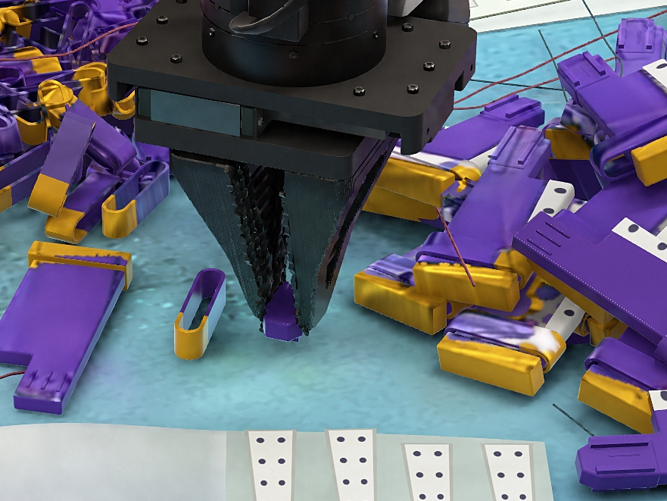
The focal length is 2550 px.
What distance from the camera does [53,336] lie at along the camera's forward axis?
834 millimetres

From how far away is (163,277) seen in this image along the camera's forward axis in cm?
88.0

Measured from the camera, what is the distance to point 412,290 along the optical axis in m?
0.85

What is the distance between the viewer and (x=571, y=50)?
98.1cm

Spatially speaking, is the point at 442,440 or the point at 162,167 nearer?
the point at 442,440

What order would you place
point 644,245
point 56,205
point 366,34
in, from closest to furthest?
point 366,34, point 644,245, point 56,205

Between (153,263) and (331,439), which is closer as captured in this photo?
(331,439)

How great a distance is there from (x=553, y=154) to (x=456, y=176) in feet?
0.12

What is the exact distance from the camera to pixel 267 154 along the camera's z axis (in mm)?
772

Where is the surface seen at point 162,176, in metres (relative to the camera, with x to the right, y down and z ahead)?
(-0.062, -0.026, 0.917)

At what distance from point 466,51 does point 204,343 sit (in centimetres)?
13.4

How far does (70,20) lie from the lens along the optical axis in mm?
971

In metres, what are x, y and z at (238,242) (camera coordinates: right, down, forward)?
(-0.030, -0.002, 0.806)

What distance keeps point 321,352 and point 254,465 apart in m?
0.07

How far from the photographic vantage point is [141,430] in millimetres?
796

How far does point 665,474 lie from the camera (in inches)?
30.54

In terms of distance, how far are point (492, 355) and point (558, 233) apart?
4.7cm
